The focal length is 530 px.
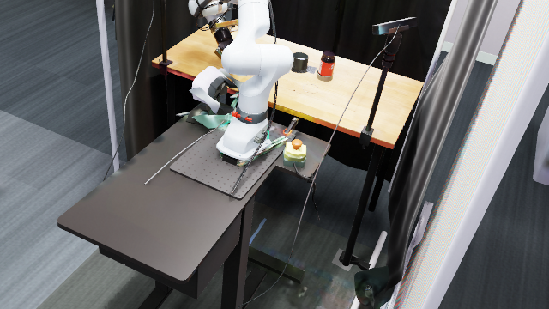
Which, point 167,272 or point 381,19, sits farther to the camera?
point 381,19

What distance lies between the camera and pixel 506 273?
285.6 centimetres

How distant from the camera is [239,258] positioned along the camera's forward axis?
6.715 feet

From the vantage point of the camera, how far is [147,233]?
169.5 centimetres

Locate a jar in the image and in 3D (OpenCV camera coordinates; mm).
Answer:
(326,63), at (244, -429, 2488)

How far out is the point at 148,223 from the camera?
1.730 meters

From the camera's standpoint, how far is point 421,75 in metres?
2.878

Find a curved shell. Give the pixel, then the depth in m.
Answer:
[213,76], 2.080 m

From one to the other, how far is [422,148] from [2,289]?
2040 millimetres

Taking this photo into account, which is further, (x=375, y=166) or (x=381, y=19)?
(x=381, y=19)

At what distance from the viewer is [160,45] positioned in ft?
8.632

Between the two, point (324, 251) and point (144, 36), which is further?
point (324, 251)

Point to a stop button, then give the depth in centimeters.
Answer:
(297, 154), 200.0 centimeters

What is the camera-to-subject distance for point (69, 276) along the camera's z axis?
2.544 m

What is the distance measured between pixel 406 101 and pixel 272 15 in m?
0.877

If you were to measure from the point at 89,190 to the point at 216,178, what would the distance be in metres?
1.392

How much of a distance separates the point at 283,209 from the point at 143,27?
4.200 feet

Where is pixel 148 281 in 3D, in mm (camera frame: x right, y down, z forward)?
(-609, 618, 2569)

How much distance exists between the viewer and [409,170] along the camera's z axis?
268.8 cm

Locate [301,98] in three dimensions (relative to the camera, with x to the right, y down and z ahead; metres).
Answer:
(0.123, -0.255, 2.402)
